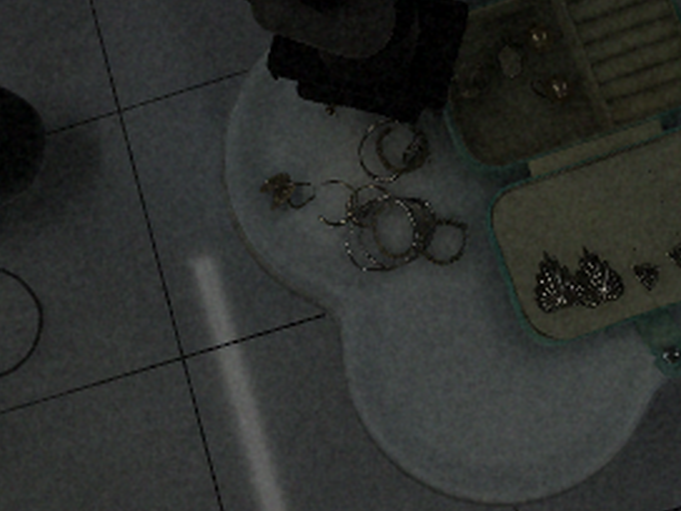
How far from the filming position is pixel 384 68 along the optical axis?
1.802ft

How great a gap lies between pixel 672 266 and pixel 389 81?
21.1 cm

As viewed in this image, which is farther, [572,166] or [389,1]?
[572,166]

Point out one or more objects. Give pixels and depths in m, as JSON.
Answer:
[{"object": "open jewelry box", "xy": [634, 66], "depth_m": 0.647}]

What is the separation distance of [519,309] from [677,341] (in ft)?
0.33

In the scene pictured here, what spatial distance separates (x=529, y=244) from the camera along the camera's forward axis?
63.5cm

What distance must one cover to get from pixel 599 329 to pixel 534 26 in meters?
0.20

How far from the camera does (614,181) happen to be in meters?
0.64

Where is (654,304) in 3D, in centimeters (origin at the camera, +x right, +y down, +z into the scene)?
(19.1, 3.0, 61.9)

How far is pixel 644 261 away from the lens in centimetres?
62.6

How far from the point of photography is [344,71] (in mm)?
555

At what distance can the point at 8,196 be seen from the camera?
1.09m

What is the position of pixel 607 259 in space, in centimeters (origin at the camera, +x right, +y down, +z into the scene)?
(16.4, 0.2, 62.8)

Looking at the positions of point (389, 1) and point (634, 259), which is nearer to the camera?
point (389, 1)

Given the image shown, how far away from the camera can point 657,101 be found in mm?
643

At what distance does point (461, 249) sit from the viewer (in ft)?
2.16

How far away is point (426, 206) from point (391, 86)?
0.388 ft
